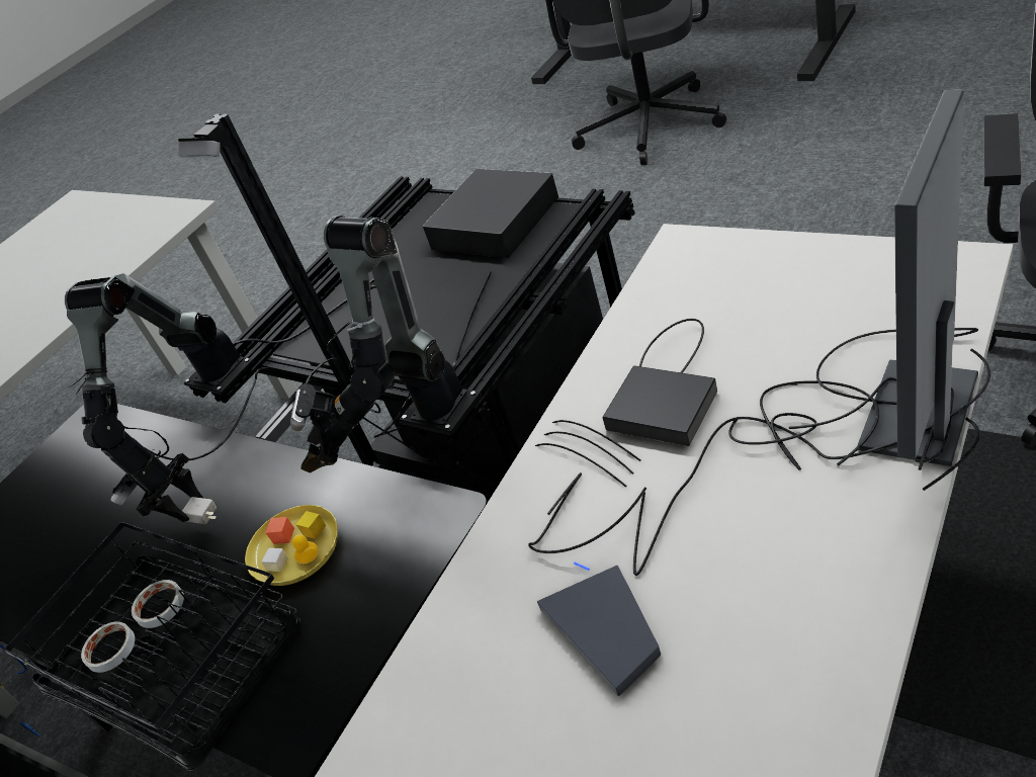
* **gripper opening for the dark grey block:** 0.1 m
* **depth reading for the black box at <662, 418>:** 1.6 m
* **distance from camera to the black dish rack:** 1.7 m
